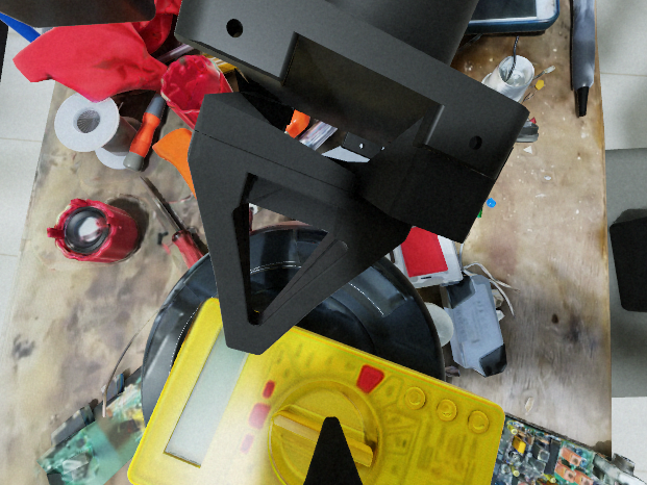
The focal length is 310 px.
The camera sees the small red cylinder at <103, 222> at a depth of 24.6 centimeters.
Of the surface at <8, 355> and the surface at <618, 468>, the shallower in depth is the surface at <618, 468>.
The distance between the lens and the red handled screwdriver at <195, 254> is 26.0 centimeters.
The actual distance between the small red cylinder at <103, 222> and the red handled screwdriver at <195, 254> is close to 7.3 centimeters.
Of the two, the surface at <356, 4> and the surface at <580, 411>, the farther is the surface at <580, 411>.
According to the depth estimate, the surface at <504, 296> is 25.2 centimeters from the camera.
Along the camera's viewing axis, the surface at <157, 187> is 28.6 centimeters out.
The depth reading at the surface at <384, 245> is 9.3 centimeters.
